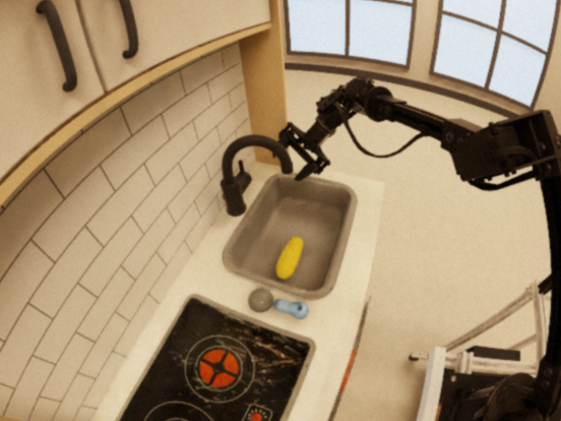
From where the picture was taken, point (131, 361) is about 26.9 cm away.
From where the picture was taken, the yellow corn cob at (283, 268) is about 39.9 cm away.
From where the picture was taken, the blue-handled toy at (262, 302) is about 31.7 cm away.
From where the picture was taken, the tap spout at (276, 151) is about 35.1 cm away.
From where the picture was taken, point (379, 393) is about 72.8 cm away.
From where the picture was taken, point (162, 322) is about 31.2 cm away.
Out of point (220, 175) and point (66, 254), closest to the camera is point (66, 254).
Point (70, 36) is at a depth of 9.1 cm.
